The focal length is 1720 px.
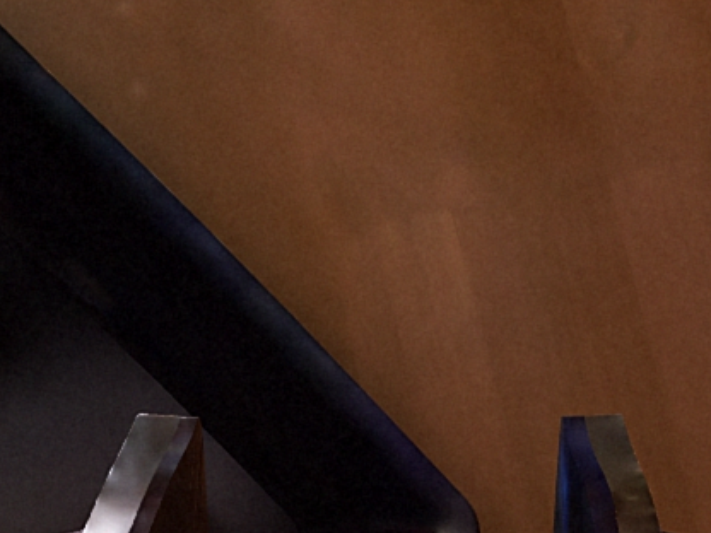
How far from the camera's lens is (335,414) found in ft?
1.103

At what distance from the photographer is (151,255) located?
0.338m

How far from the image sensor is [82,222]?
1.137 ft

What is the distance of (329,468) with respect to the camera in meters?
0.356

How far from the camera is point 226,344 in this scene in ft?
1.133

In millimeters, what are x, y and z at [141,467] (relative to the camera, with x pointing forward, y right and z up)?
(187, -23, -22)

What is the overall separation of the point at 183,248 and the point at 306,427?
4.7 centimetres

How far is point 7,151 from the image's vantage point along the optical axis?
34.4 centimetres

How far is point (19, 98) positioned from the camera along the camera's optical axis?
0.324m

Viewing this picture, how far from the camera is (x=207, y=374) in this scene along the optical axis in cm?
36.1

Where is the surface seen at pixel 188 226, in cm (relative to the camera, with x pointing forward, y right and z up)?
(32.9, -3.2, 0.8)

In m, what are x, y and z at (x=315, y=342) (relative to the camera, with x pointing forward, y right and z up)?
(0.335, -0.008, -0.015)

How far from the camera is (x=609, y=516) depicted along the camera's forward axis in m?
0.176
